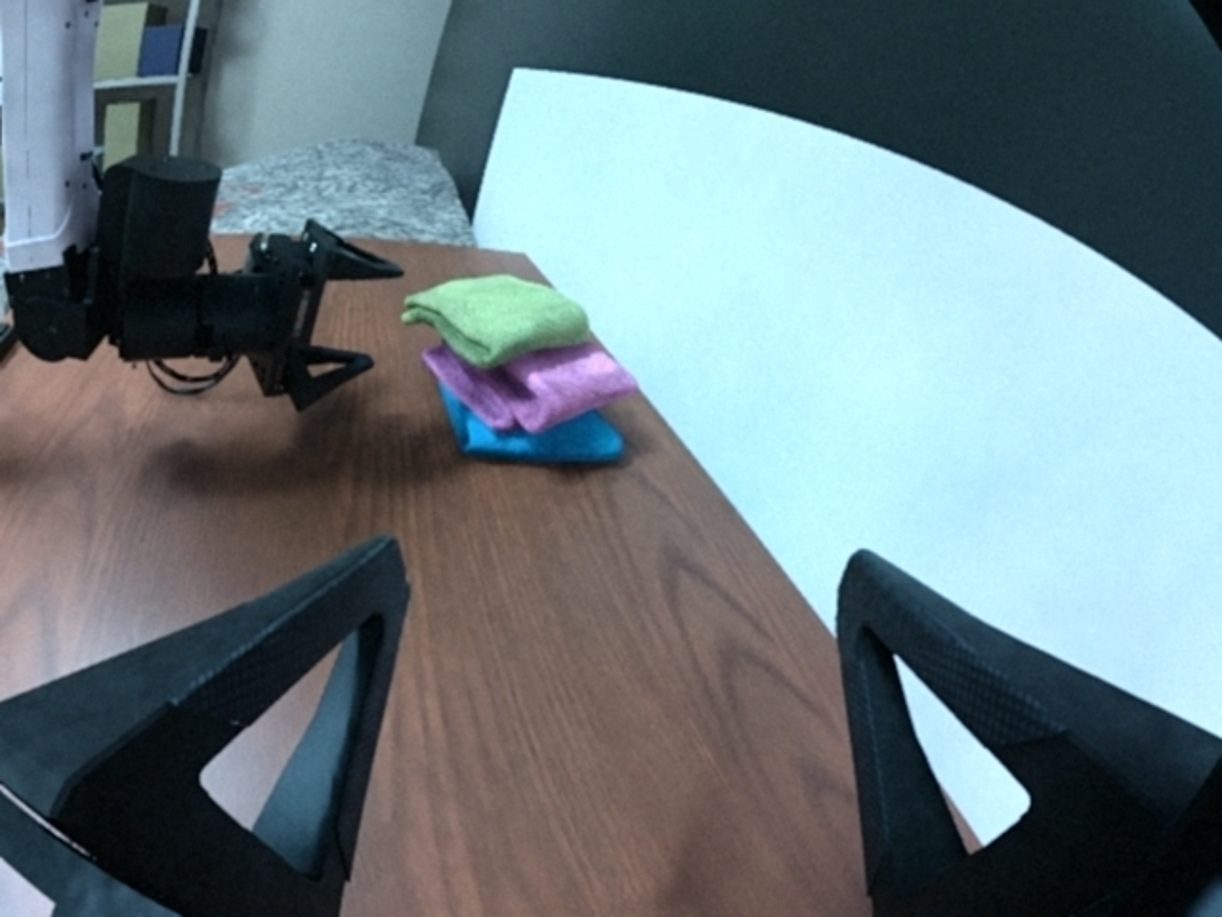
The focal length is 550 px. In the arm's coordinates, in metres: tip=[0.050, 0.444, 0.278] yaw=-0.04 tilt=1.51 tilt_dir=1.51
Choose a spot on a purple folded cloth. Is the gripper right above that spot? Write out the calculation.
Purple folded cloth: pixel (501, 419)
Going straight down, the gripper lands at: (482, 843)
Gap right in the image ≈ -0.051 m (measured in the arm's xy plane; from this camera angle, the point appears right of the landing spot)
Gap up in the image ≈ 0.313 m
Image right, in the arm's axes = (cos(yaw), sin(yaw)) = (cos(-0.04), sin(-0.04)) = (0.999, -0.040)
Image up, in the arm's axes = (-sin(yaw), cos(yaw)) = (0.040, 0.999)
Move = gap right * image right + gap up * image up = -0.051 * (0.999, -0.040) + 0.313 * (0.040, 0.999) = (-0.038, 0.315) m
New position = tip + move = (0.050, 0.444) + (-0.038, 0.315) = (0.012, 0.759) m
Distance to move = sqrt((-0.038)^2 + 0.315^2) = 0.317 m
Lined up (within 0.02 m)? 0.317 >= 0.02, so no
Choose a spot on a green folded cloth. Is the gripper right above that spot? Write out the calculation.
Green folded cloth: pixel (478, 323)
Going straight down, the gripper lands at: (482, 843)
Gap right in the image ≈ -0.089 m
Gap up in the image ≈ 0.338 m
Image right, in the arm's axes = (cos(yaw), sin(yaw)) = (cos(-0.04), sin(-0.04)) = (0.999, -0.040)
Image up, in the arm's axes = (-sin(yaw), cos(yaw)) = (0.040, 0.999)
Move = gap right * image right + gap up * image up = -0.089 * (0.999, -0.040) + 0.338 * (0.040, 0.999) = (-0.075, 0.341) m
New position = tip + move = (0.050, 0.444) + (-0.075, 0.341) = (-0.025, 0.785) m
Distance to move = sqrt((-0.075)^2 + 0.341^2) = 0.349 m
Lined up (within 0.02 m)? 0.349 >= 0.02, so no
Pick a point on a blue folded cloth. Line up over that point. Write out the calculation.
Blue folded cloth: pixel (526, 446)
Going straight down, the gripper lands at: (482, 843)
Gap right in the image ≈ -0.024 m (measured in the arm's xy plane; from this camera angle, the point appears right of the landing spot)
Gap up in the image ≈ 0.309 m
Image right, in the arm's axes = (cos(yaw), sin(yaw)) = (cos(-0.04), sin(-0.04)) = (0.999, -0.040)
Image up, in the arm's axes = (-sin(yaw), cos(yaw)) = (0.040, 0.999)
Move = gap right * image right + gap up * image up = -0.024 * (0.999, -0.040) + 0.309 * (0.040, 0.999) = (-0.012, 0.310) m
New position = tip + move = (0.050, 0.444) + (-0.012, 0.310) = (0.038, 0.754) m
Distance to move = sqrt((-0.012)^2 + 0.310^2) = 0.310 m
Lined up before moving (within 0.02 m)? 0.310 >= 0.02, so no
